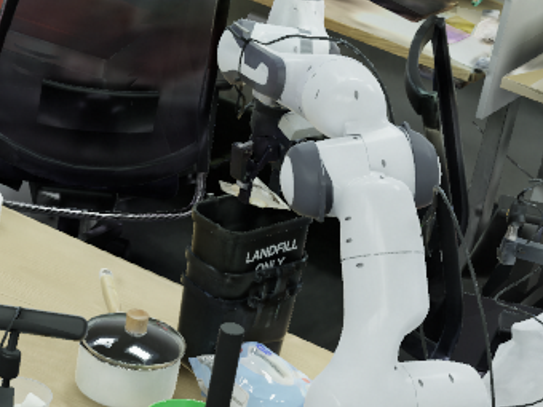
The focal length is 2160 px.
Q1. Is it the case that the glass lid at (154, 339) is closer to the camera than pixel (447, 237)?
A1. yep

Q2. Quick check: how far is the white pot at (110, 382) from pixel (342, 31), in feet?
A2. 6.9 feet or so.

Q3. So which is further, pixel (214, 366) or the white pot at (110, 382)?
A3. The white pot at (110, 382) is the farther one.

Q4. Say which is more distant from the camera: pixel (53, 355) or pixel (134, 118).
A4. Pixel (134, 118), it's more distant.

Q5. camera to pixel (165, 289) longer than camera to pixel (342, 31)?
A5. nope

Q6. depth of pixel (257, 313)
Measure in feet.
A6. 11.4 feet or so.

